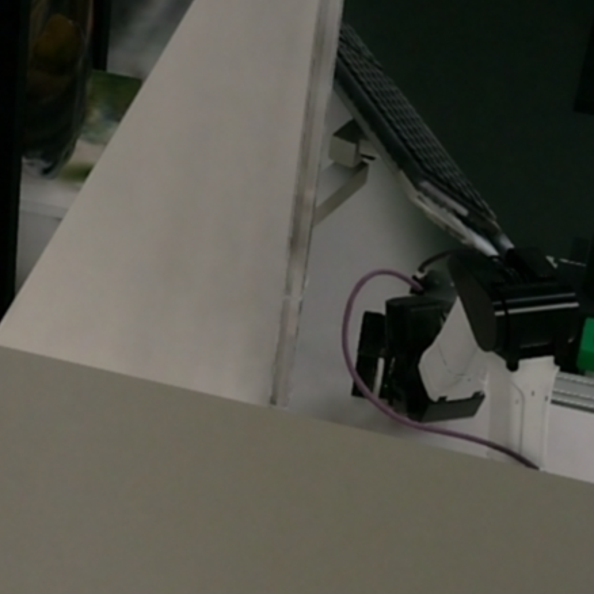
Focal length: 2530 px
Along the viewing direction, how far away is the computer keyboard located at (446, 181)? Somewhere near 2.77 meters.
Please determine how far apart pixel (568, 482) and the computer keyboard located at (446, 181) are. About 1.30 meters apart.
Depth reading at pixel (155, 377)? About 2.08 meters.
